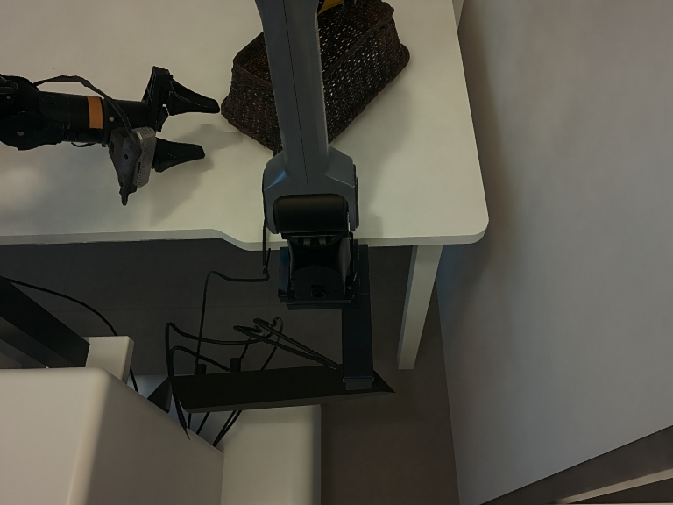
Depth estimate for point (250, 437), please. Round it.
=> 105 centimetres.
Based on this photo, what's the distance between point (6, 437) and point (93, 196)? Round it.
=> 39 centimetres.
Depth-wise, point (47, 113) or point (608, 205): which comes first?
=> Point (608, 205).
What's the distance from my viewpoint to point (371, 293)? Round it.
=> 154 centimetres.
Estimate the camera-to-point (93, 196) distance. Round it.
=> 82 centimetres.
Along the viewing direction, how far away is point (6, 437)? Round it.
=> 54 centimetres.
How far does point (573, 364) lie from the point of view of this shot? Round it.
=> 61 centimetres.
